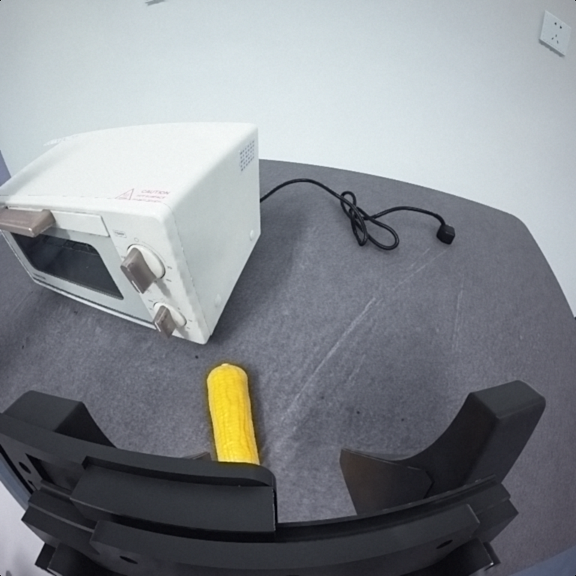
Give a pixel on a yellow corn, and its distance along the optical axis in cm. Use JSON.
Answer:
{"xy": [235, 388], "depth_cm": 25.9}

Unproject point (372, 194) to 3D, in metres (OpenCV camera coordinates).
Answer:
(0.187, -0.207, 0.580)

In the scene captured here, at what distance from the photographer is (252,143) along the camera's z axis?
0.294 metres

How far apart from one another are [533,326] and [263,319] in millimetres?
468

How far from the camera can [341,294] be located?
1.284 feet

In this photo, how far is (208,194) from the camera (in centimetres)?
22.6

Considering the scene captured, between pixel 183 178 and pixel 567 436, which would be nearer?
pixel 183 178

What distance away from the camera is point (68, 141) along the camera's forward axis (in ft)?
1.030

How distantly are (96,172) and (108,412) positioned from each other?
265 millimetres

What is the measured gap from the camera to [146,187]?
0.190 meters

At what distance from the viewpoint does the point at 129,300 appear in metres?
0.276

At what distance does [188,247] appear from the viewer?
216 millimetres

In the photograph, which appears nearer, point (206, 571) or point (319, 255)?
point (206, 571)

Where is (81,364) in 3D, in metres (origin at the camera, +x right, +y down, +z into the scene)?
(-0.276, 0.102, 0.294)

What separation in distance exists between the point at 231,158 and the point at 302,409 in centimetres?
27.1

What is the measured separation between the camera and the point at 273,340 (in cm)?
34.0

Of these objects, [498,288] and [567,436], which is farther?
[498,288]

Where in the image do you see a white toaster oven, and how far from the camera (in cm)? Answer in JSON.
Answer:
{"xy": [76, 210], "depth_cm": 18.3}

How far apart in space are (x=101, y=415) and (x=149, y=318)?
13.6cm

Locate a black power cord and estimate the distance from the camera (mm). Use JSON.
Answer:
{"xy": [444, 232], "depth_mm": 467}
